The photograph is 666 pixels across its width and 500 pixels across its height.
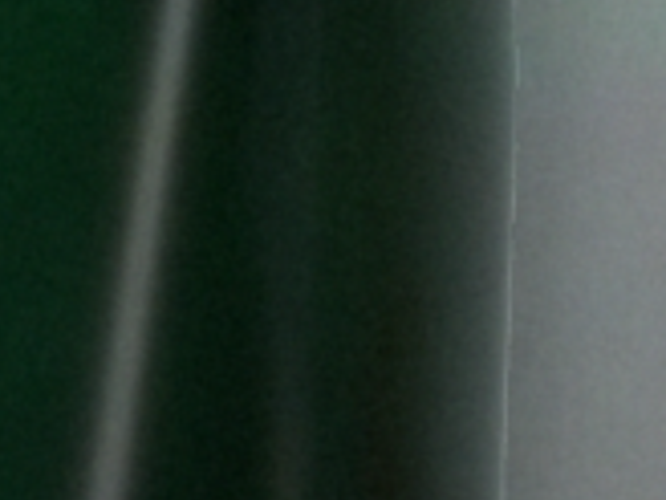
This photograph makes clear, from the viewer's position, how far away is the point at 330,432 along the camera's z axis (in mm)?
77

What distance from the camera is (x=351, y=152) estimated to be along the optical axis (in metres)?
0.077

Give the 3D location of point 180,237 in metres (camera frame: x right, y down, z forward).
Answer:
(-0.005, 0.000, 0.073)

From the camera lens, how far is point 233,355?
74 mm

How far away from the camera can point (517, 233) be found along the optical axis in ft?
0.378

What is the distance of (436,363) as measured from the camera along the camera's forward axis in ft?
0.266

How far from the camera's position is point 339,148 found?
7.6 cm

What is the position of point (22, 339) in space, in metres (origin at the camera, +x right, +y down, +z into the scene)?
(-0.011, 0.003, 0.072)

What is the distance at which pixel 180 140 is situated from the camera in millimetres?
73

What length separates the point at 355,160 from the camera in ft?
0.252

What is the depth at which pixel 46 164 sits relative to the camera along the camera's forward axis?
0.236 feet
